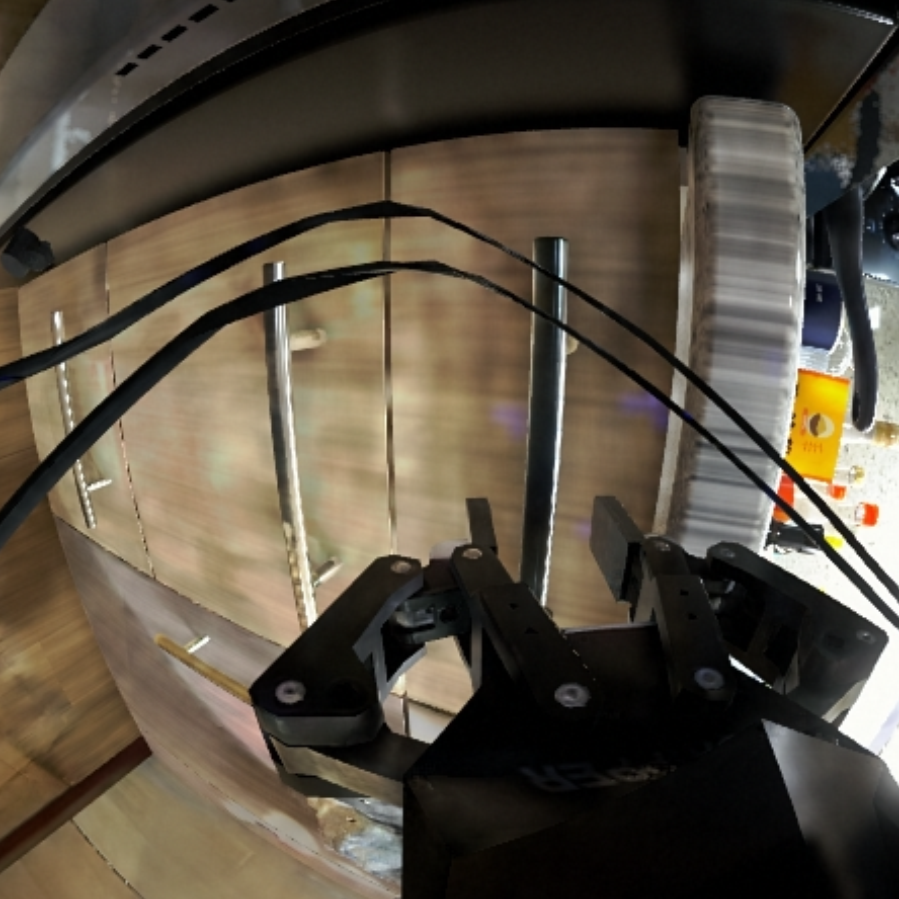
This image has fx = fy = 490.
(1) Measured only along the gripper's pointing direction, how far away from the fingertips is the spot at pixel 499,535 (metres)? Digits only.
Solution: 0.045
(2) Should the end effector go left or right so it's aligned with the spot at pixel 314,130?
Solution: left
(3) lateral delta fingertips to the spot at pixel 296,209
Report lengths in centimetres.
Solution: 11.0 to the left
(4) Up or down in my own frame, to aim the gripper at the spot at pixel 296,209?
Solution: up
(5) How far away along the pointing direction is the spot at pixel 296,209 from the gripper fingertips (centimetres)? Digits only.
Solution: 9.5
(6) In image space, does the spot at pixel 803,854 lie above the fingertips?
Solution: no
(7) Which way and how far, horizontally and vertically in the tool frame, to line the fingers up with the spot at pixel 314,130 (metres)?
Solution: 0.092 to the left and 0.159 up
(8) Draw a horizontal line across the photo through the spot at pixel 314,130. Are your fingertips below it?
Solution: yes
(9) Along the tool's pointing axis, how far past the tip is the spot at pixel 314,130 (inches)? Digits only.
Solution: 2.5
